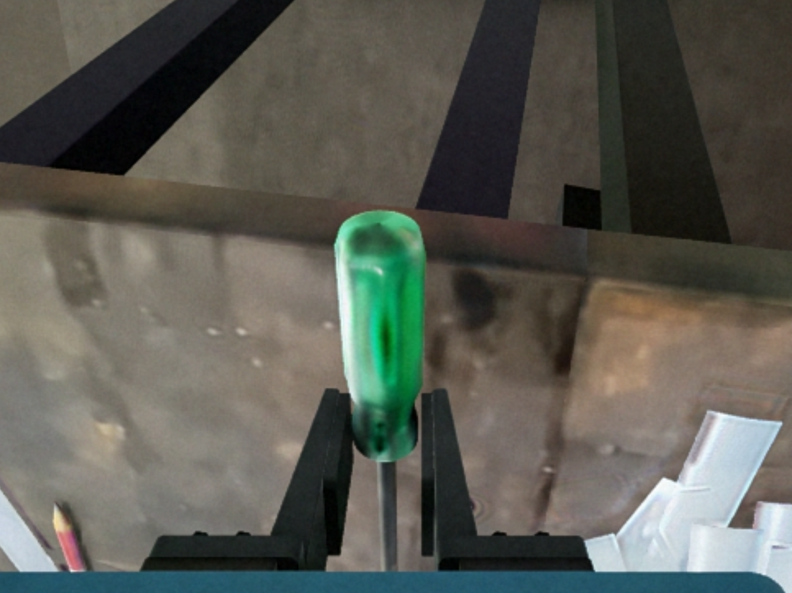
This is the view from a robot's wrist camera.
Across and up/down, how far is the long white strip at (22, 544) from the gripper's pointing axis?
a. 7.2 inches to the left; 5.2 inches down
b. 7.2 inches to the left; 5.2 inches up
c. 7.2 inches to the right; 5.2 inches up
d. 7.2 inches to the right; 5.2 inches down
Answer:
a
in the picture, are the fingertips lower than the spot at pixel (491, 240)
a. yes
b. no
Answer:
a
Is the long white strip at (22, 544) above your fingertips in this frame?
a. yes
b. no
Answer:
b
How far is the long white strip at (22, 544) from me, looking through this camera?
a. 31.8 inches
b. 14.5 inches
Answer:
b
